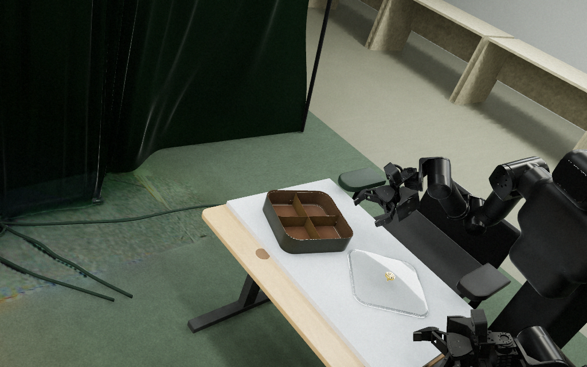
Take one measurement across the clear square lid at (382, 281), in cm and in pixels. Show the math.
Real size ≈ 25.9 cm
Edges: (349, 274), (423, 291)
Apparent size = sqrt((423 - 349)^2 + (291 - 274)^2) = 76 px
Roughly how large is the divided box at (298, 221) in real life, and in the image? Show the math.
Real size ≈ 27.7 cm
Edges: (267, 221), (346, 221)
Apparent size = 346 - 267 = 79 px
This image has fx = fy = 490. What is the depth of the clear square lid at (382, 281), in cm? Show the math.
Distance = focal length * real size / apparent size = 490 * 25.9 / 76 = 167.0 cm
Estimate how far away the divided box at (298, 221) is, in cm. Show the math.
Distance = focal length * real size / apparent size = 490 * 27.7 / 79 = 171.8 cm
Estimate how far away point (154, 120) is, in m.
2.60
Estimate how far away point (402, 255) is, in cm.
175.7
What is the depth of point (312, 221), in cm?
170.4
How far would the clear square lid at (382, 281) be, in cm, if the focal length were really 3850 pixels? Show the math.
Distance = focal length * real size / apparent size = 3850 * 25.9 / 76 = 1312.0 cm
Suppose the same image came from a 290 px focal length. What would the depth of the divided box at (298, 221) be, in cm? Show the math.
Distance = focal length * real size / apparent size = 290 * 27.7 / 79 = 101.7 cm
